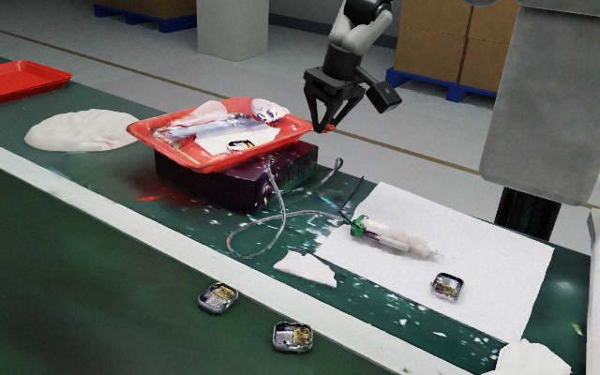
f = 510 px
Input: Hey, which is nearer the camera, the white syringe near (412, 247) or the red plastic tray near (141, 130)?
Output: The white syringe.
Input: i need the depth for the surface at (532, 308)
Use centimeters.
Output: The camera is 67.9 cm from the surface at (532, 308).
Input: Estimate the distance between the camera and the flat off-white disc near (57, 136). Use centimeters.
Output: Its depth is about 100.8 cm.
